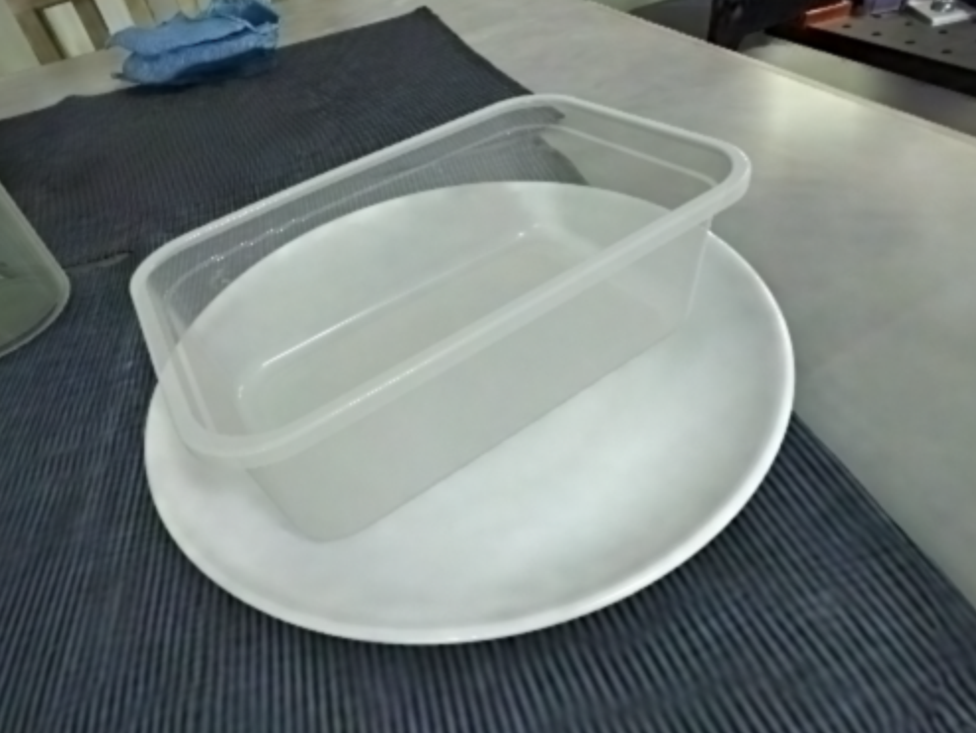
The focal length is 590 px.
**Is the clear plastic container at pixel column 520, row 210 more than 60mm wide, edge to edge? Yes or no?**
Yes.

**Do you think the blue cloth at pixel column 240, row 52 or the clear plastic container at pixel column 520, row 210 is closer to the camera?**
The clear plastic container.

